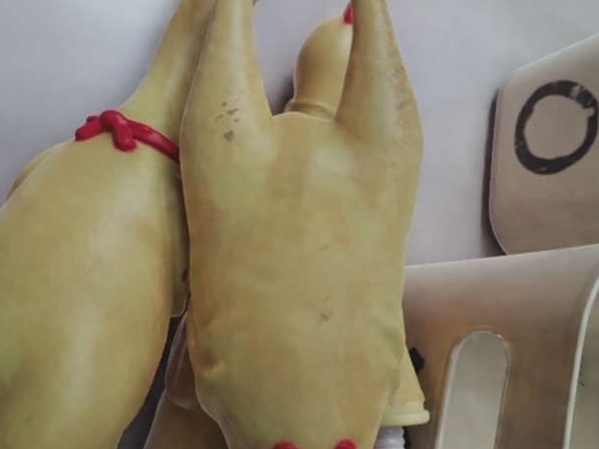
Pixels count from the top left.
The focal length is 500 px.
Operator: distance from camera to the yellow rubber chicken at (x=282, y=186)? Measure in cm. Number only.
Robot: 16.1
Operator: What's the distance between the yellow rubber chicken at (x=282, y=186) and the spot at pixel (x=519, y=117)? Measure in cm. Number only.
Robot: 25.4
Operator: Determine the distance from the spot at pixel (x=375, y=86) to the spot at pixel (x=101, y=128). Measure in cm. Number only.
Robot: 10.1
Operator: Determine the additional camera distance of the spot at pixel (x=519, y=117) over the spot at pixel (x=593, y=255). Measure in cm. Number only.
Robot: 16.5
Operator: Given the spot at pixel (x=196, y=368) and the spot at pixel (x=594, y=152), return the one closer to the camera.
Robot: spot at pixel (x=196, y=368)
